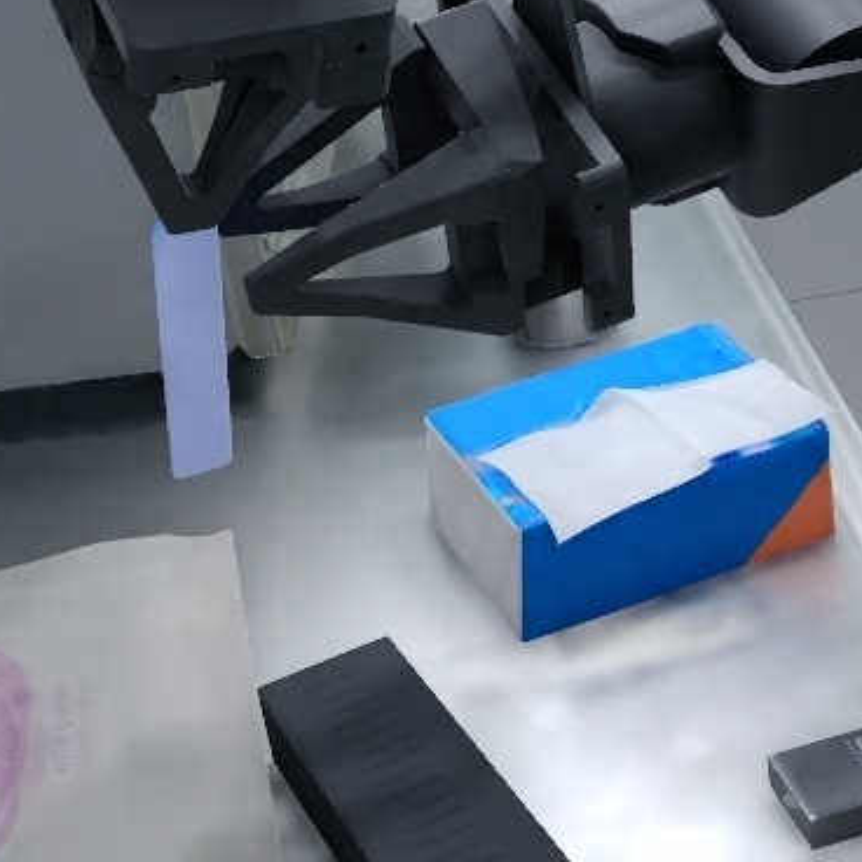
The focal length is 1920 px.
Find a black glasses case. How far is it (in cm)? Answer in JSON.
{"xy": [371, 731], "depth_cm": 65.0}
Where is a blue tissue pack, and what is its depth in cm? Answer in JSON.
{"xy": [647, 464], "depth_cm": 72.0}
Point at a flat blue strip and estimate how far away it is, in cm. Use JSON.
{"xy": [193, 390], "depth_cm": 57.4}
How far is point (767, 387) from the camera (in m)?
0.747
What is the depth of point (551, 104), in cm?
52.9
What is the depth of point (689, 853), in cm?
62.0
